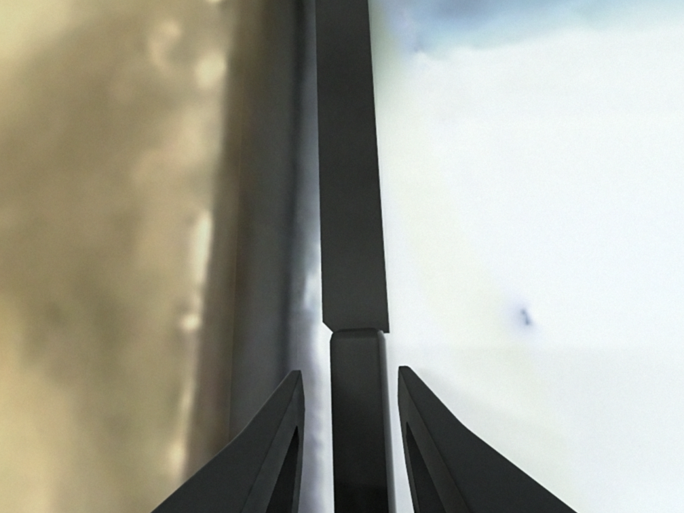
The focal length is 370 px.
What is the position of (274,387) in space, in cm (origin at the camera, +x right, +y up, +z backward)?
(-2.2, -4.2, -11.8)

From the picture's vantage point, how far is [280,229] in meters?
0.133

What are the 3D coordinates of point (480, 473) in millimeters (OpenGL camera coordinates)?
(22, -34, -58)

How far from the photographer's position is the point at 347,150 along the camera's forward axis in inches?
5.64

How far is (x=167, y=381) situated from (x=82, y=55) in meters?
0.139

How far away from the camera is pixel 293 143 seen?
152 mm

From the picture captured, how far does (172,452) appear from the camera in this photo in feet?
0.319

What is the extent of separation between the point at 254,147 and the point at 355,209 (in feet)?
0.137

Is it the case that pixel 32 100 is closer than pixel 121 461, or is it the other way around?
pixel 121 461

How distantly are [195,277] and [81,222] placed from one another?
5.6 cm

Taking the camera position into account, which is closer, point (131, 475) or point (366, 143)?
point (131, 475)

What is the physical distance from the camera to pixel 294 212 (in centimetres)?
14.7

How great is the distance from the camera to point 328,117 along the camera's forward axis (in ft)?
0.491

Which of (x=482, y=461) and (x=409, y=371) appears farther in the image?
(x=409, y=371)

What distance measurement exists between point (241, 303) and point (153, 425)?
41 mm

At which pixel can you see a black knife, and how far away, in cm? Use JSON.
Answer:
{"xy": [340, 165], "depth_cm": 14.3}

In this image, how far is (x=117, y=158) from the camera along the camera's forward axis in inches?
5.09

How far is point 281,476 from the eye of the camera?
90 mm
